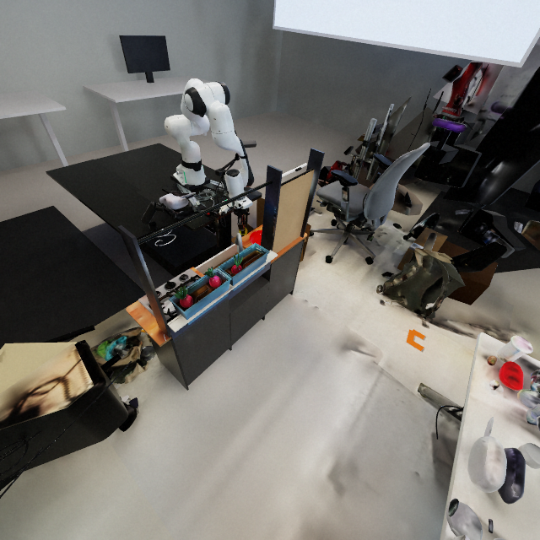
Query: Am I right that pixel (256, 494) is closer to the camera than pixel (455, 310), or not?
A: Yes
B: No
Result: A
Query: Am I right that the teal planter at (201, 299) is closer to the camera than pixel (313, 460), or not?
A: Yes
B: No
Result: A
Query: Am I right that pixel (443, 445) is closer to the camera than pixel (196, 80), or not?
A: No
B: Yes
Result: A
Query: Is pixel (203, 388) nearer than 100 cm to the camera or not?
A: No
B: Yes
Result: A
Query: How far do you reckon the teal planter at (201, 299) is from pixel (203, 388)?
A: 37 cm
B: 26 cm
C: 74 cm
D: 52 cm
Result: C
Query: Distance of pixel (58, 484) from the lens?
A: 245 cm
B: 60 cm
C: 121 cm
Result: C
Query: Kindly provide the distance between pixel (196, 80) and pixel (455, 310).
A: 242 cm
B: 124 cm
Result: A
